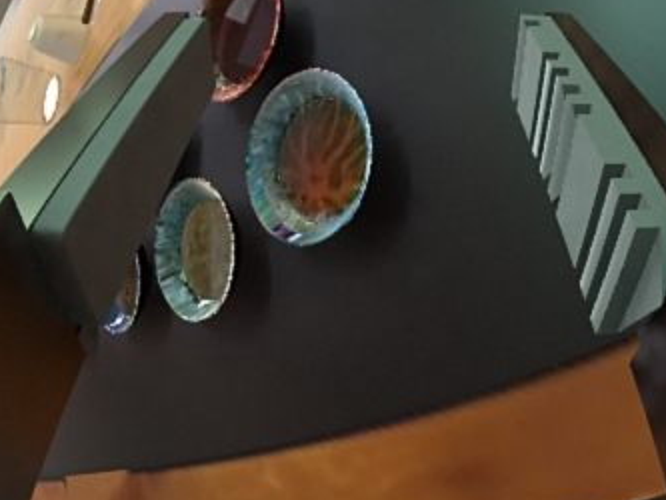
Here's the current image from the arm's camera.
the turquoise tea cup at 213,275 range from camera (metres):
0.345
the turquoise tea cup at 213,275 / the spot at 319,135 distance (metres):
0.114
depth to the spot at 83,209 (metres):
0.044
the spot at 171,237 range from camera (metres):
0.369
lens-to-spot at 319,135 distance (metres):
0.283
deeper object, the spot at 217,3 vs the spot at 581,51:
spot at 217,3
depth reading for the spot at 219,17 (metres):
0.340
